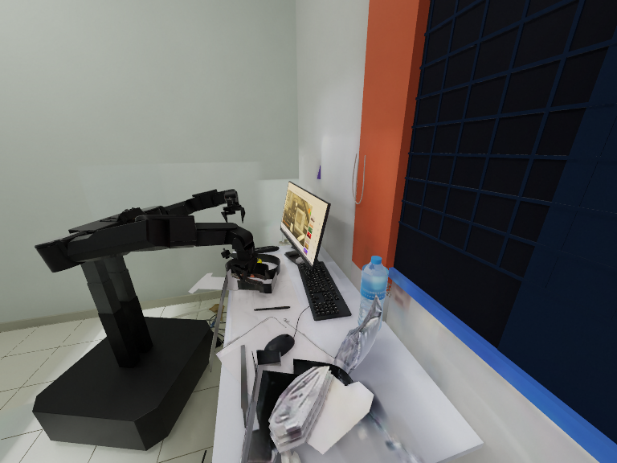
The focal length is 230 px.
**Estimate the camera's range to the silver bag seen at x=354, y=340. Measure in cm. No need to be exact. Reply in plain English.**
I'd estimate 68 cm.

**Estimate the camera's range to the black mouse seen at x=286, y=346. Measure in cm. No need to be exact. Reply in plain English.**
I'd estimate 70 cm.

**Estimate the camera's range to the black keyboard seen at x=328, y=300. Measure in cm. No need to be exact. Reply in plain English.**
I'd estimate 93 cm.

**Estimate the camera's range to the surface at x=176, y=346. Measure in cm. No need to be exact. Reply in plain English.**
I'd estimate 133 cm.

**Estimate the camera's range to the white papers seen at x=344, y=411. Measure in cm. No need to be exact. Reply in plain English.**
I'd estimate 49 cm.

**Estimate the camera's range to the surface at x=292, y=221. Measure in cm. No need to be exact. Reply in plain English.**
I'd estimate 125 cm.

